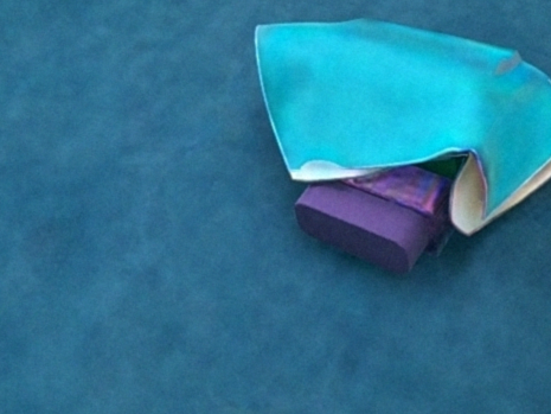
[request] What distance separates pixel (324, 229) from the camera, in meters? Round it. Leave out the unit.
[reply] 0.43
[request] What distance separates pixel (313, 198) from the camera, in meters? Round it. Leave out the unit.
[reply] 0.42
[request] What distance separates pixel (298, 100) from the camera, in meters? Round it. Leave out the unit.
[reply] 0.43
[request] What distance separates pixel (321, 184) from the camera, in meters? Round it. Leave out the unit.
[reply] 0.43
